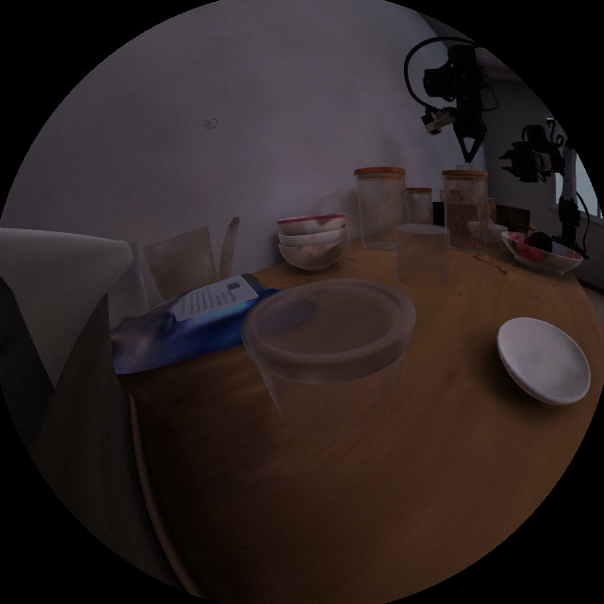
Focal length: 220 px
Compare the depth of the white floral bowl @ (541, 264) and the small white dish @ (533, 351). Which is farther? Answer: the white floral bowl
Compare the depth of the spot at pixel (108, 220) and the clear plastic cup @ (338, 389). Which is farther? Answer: the spot at pixel (108, 220)
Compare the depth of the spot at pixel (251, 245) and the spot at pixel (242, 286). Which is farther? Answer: the spot at pixel (251, 245)
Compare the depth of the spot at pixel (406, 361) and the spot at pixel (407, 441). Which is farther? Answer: the spot at pixel (406, 361)
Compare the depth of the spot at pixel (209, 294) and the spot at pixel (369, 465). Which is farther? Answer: the spot at pixel (209, 294)
